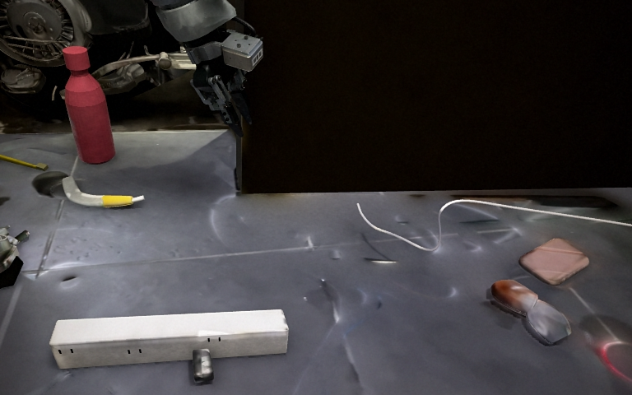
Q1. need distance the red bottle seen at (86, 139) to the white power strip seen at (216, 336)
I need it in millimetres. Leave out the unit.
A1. 510

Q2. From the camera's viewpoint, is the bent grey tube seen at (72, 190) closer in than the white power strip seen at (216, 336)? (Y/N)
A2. N

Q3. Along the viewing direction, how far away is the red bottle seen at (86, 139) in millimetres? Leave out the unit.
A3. 853

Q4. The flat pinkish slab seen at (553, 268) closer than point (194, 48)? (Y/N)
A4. N

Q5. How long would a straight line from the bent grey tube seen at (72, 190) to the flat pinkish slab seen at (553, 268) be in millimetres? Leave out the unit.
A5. 835

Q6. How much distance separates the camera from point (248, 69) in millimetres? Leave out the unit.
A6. 608

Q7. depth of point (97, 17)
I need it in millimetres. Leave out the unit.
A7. 1035

